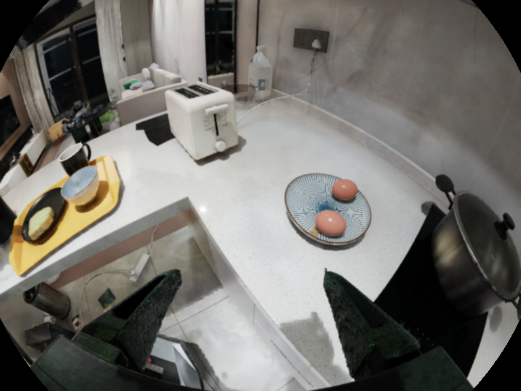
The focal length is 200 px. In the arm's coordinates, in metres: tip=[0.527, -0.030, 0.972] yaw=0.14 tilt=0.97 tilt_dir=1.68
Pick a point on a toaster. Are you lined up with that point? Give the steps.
Toaster: at (193, 127)
Spot straight below the gripper: (251, 343)
Error right in the picture ≈ -0.140 m
Error up in the picture ≈ 0.359 m
Picture right, in the arm's axes = (cos(yaw), sin(yaw)) = (cos(0.14), sin(0.14)) = (0.990, 0.140)
Picture up, in the arm's axes = (-sin(yaw), cos(yaw)) = (-0.140, 0.990)
Move = error right * picture right + error up * picture up = -0.140 * (0.990, 0.140) + 0.359 * (-0.140, 0.990) = (-0.189, 0.336) m
Goal = tip + move = (0.527, -0.030) + (-0.189, 0.336) = (0.338, 0.306) m
Length of the move = sqrt((-0.189)^2 + 0.336^2) = 0.386 m
Lined up (within 0.02 m)? 0.386 >= 0.02, so no
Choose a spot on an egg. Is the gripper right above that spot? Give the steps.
Egg: at (324, 224)
Spot straight below the gripper: (251, 343)
Error right in the picture ≈ 0.118 m
Error up in the picture ≈ 0.150 m
Picture right, in the arm's axes = (cos(yaw), sin(yaw)) = (cos(0.14), sin(0.14)) = (0.990, 0.140)
Picture up, in the arm's axes = (-sin(yaw), cos(yaw)) = (-0.140, 0.990)
Move = error right * picture right + error up * picture up = 0.118 * (0.990, 0.140) + 0.150 * (-0.140, 0.990) = (0.096, 0.165) m
Goal = tip + move = (0.527, -0.030) + (0.096, 0.165) = (0.623, 0.135) m
Length of the move = sqrt(0.096^2 + 0.165^2) = 0.191 m
Lined up (within 0.02 m)? 0.191 >= 0.02, so no
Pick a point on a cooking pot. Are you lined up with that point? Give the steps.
Cooking pot: at (459, 288)
Spot straight below the gripper: (251, 343)
Error right in the picture ≈ 0.366 m
Error up in the picture ≈ -0.017 m (measured in the arm's xy plane; from this camera angle, the point appears above the landing spot)
Picture right, in the arm's axes = (cos(yaw), sin(yaw)) = (cos(0.14), sin(0.14)) = (0.990, 0.140)
Picture up, in the arm's axes = (-sin(yaw), cos(yaw)) = (-0.140, 0.990)
Move = error right * picture right + error up * picture up = 0.366 * (0.990, 0.140) + (-0.017) * (-0.140, 0.990) = (0.365, 0.034) m
Goal = tip + move = (0.527, -0.030) + (0.365, 0.034) = (0.892, 0.004) m
Length of the move = sqrt(0.365^2 + 0.034^2) = 0.367 m
Lined up (within 0.02 m)? 0.367 >= 0.02, so no
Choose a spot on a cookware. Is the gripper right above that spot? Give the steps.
Cookware: at (473, 224)
Spot straight below the gripper: (251, 343)
Error right in the picture ≈ 0.394 m
Error up in the picture ≈ 0.070 m
Picture right, in the arm's axes = (cos(yaw), sin(yaw)) = (cos(0.14), sin(0.14)) = (0.990, 0.140)
Picture up, in the arm's axes = (-sin(yaw), cos(yaw)) = (-0.140, 0.990)
Move = error right * picture right + error up * picture up = 0.394 * (0.990, 0.140) + 0.070 * (-0.140, 0.990) = (0.380, 0.124) m
Goal = tip + move = (0.527, -0.030) + (0.380, 0.124) = (0.907, 0.094) m
Length of the move = sqrt(0.380^2 + 0.124^2) = 0.400 m
Lined up (within 0.02 m)? 0.400 >= 0.02, so no
